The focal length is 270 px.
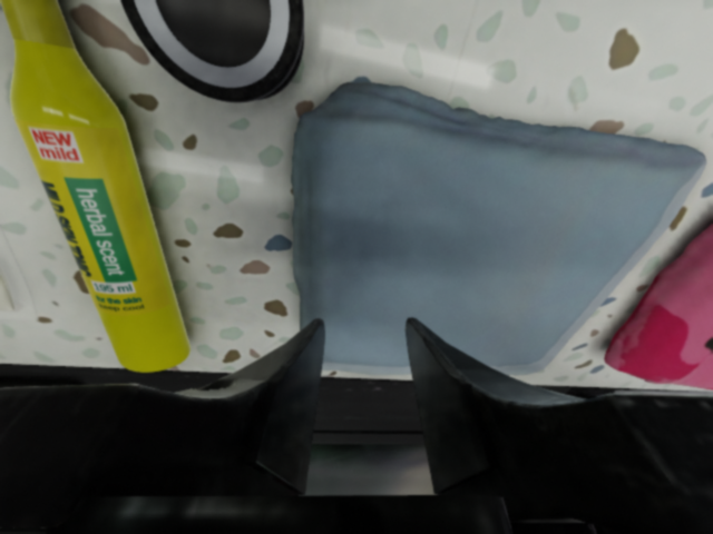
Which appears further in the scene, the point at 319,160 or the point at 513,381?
the point at 319,160

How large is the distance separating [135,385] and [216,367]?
24.5 centimetres

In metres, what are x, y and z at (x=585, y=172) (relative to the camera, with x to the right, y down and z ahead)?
(0.142, -0.058, 0.170)

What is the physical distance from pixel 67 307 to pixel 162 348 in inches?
3.19

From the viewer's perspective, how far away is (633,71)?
15.0 centimetres

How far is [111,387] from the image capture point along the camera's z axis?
3.2 cm

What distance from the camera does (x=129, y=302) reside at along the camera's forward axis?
16.3 cm

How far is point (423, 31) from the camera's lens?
0.436 feet

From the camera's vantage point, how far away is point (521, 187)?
0.171 metres

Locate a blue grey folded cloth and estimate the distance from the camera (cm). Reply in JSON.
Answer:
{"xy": [421, 215], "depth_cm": 17.5}

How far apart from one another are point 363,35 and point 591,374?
1.250ft

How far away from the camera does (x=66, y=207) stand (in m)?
0.133

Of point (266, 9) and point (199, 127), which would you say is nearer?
point (266, 9)

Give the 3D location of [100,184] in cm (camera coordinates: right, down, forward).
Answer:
(-12.2, -4.0, 13.1)

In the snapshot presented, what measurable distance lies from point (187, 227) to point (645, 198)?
0.986 ft

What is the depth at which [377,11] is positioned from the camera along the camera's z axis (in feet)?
0.419

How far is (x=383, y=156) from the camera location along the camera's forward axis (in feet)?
0.508

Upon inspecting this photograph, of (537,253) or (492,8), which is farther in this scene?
(537,253)

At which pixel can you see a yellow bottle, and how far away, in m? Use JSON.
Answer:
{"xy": [120, 237], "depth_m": 0.145}
